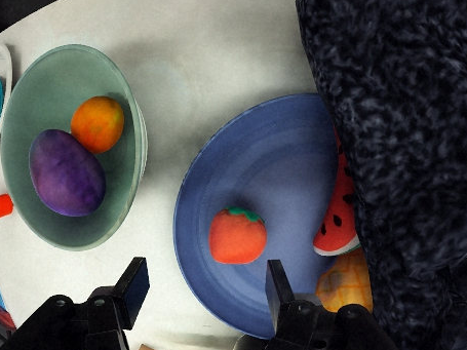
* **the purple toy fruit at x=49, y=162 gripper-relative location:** Left 5 inches, up 2 inches, forward 1 inch
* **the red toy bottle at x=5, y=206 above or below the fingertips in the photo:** Above
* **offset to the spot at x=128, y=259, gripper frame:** Left 4 inches, down 3 inches, forward 4 inches
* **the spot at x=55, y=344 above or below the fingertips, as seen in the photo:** Below
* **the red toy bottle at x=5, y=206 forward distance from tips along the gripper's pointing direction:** 5 inches
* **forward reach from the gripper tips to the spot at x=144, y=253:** 4 inches
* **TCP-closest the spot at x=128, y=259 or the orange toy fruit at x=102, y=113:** The orange toy fruit at x=102, y=113
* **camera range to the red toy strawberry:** 7 inches
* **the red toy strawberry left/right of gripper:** Right
